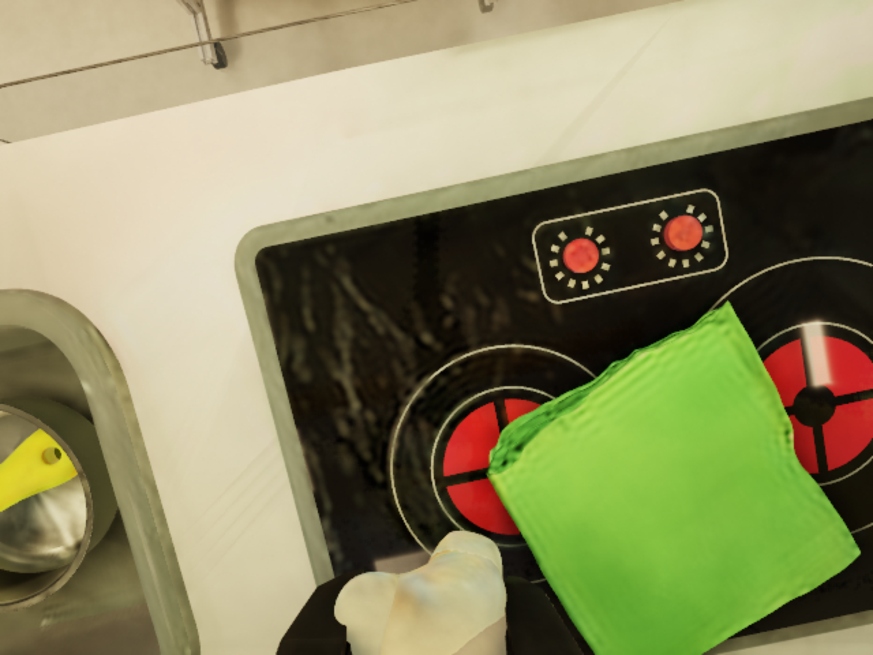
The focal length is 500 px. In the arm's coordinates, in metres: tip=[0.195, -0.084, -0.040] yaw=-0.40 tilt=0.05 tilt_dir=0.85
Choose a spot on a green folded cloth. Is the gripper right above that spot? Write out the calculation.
Green folded cloth: at (664, 561)
Spot straight below the gripper: (428, 523)
Offset right in the picture ≈ 0.085 m
Offset up in the picture ≈ -0.012 m
Picture right, in the arm's axes = (cos(yaw), sin(yaw)) = (cos(-0.40), sin(-0.40)) = (0.921, -0.389)
Picture up, in the arm's axes = (-sin(yaw), cos(yaw)) = (0.389, 0.921)
Move = offset right * picture right + offset up * picture up = 0.085 * (0.921, -0.389) + (-0.012) * (0.389, 0.921) = (0.074, -0.044) m
New position = tip + move = (0.195, -0.084) + (0.074, -0.044) = (0.269, -0.128) m
Length of the move = sqrt(0.074^2 + (-0.044)^2) = 0.086 m
Lined up (within 0.02 m)? 0.086 >= 0.02, so no
